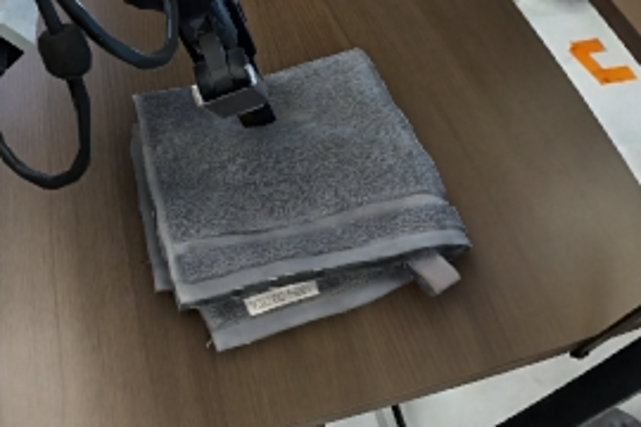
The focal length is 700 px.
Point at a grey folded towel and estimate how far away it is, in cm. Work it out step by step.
Pixel: (369, 226)
Edge pixels: (145, 232), (429, 157)
Span in pixels = √((429 − 145)² + (232 − 157)²) = 294 px
Actual span ≈ 17.6 cm
Distance = focal length × actual span ÷ span in pixels = 700 × 17.6 ÷ 294 = 41.9 cm
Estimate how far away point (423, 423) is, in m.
1.088
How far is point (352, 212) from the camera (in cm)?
40.5
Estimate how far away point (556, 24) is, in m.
1.651
